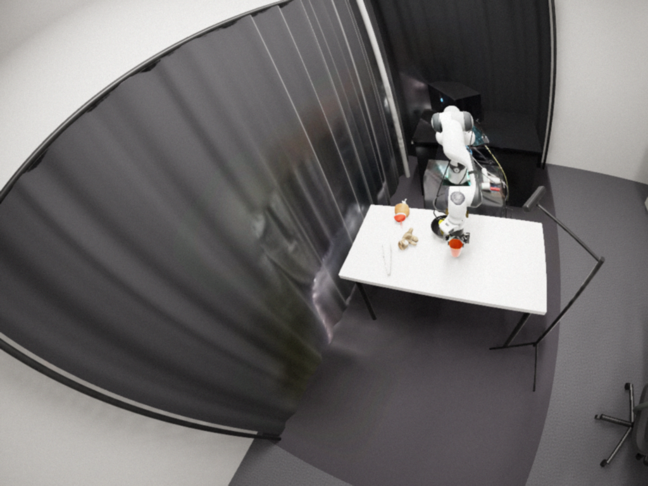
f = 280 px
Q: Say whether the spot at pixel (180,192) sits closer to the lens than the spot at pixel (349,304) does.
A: Yes
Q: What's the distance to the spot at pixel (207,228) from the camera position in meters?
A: 1.10 metres
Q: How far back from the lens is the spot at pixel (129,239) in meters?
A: 0.80 metres
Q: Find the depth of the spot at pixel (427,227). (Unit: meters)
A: 1.66 metres
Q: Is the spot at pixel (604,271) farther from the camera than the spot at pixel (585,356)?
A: Yes
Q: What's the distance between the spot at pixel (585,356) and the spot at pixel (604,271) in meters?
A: 0.85 metres
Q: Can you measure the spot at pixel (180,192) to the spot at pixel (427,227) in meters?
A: 1.38 metres
